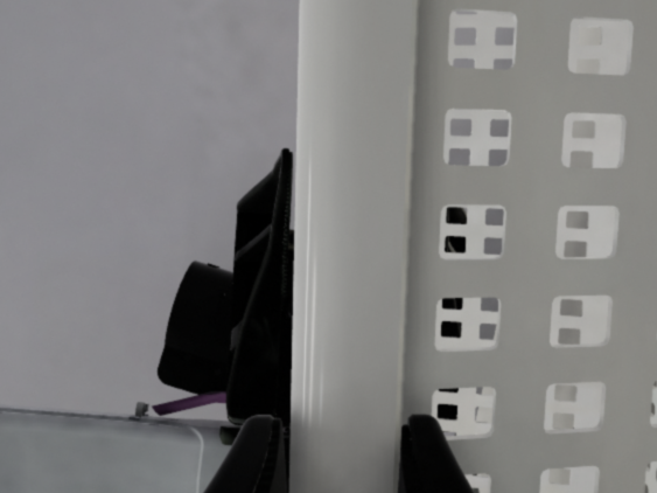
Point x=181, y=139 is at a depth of 69 centimetres.
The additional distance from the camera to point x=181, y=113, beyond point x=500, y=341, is 58 centimetres.
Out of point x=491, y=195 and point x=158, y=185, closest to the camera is point x=491, y=195.
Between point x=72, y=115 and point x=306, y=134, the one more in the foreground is point x=306, y=134.
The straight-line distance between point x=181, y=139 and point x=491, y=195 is 61 centimetres.
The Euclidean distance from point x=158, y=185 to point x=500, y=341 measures 62 centimetres.
